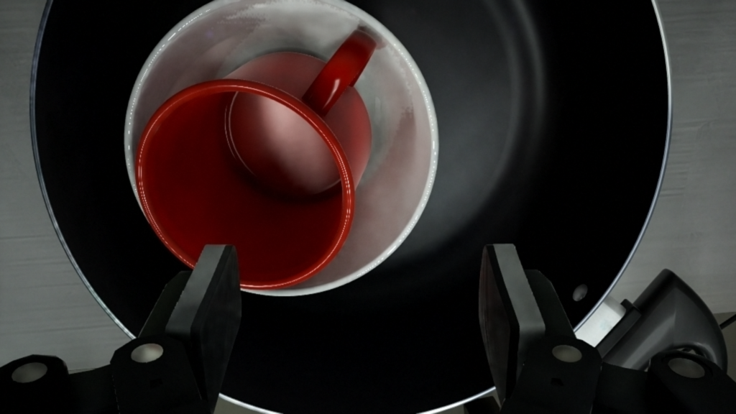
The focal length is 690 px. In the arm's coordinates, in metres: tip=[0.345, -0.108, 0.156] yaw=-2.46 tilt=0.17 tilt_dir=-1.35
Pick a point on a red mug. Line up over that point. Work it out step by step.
Red mug: pixel (206, 171)
Spot straight below the gripper: (343, 179)
Offset right in the picture ≈ -0.063 m
Offset up in the picture ≈ -0.012 m
Picture right, in the arm's axes = (cos(yaw), sin(yaw)) = (cos(-2.46), sin(-2.46)) = (-0.777, -0.630)
Picture up, in the arm's axes = (-sin(yaw), cos(yaw)) = (0.630, -0.777)
Move = offset right · picture right + offset up · picture up = -0.063 · (-0.777, -0.630) + (-0.012) · (0.630, -0.777) = (0.041, 0.049) m
New position = tip + move = (0.345, -0.108) + (0.041, 0.049) = (0.386, -0.059) m
Length of the move = √(0.041² + 0.049²) = 0.064 m
Lined up before the move (within 0.02 m)? 0.064 ≥ 0.02, so no
